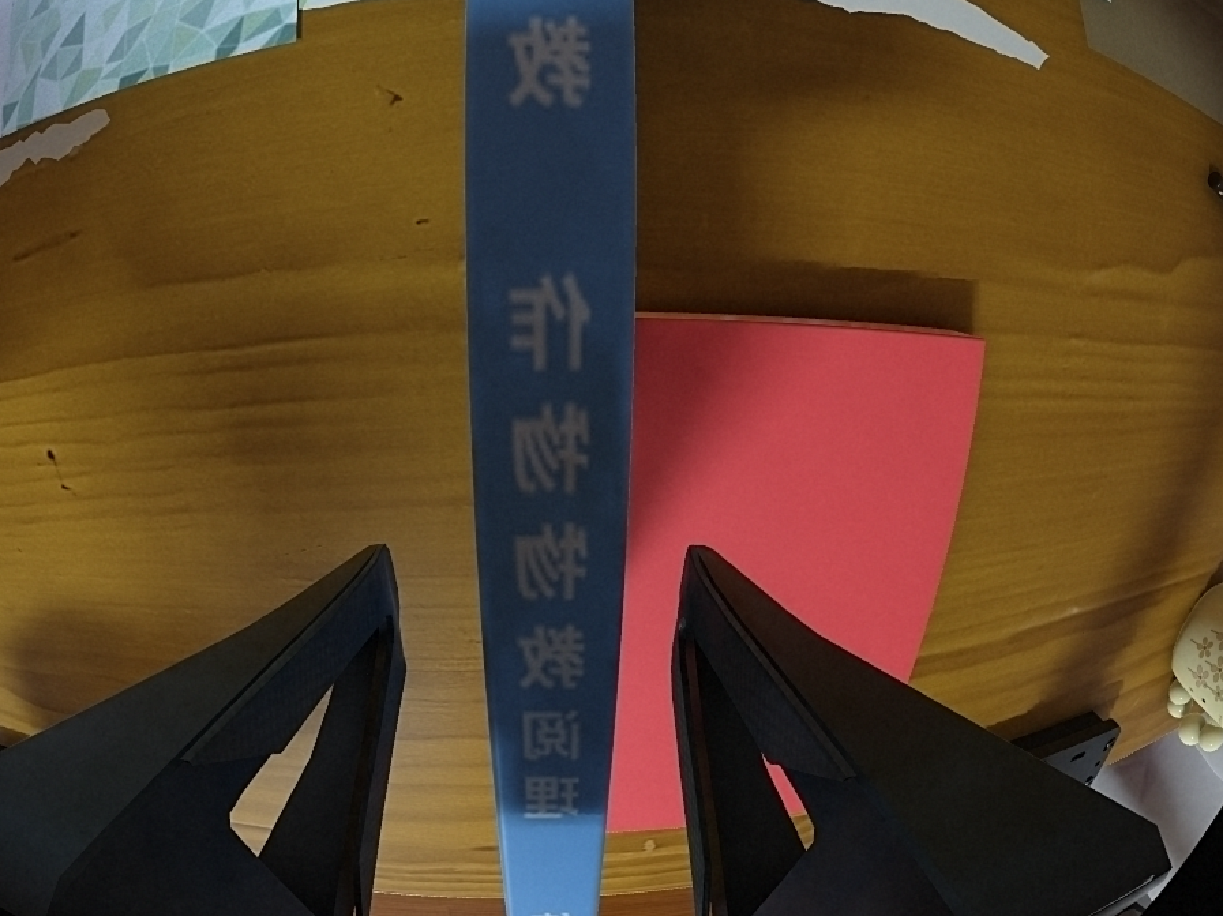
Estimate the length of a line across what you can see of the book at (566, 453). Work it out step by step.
True size ≈ 1.5 cm
Endpoints: (471, 453), (630, 453)
Apparent size = 630 - 471 = 159 px
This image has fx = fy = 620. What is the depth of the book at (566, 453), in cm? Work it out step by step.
Distance = focal length × true size / apparent size = 620 × 1.5 / 159 = 5.8 cm
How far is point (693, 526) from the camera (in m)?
0.212
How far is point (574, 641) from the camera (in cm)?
6.6
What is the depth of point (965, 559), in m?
0.249
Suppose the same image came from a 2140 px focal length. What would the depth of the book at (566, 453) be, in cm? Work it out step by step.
Distance = focal length × true size / apparent size = 2140 × 1.5 / 159 = 20.2 cm
